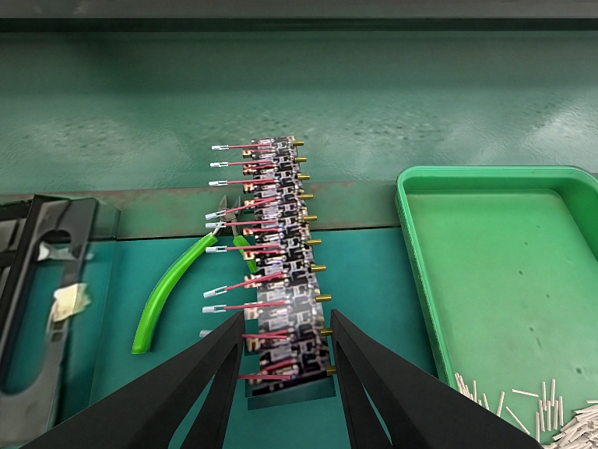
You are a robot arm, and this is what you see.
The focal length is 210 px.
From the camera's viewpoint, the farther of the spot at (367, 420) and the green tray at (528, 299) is the green tray at (528, 299).
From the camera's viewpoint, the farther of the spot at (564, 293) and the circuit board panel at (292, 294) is the spot at (564, 293).
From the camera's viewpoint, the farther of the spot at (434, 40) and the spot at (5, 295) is the spot at (434, 40).
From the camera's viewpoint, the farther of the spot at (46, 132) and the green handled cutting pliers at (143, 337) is the spot at (46, 132).
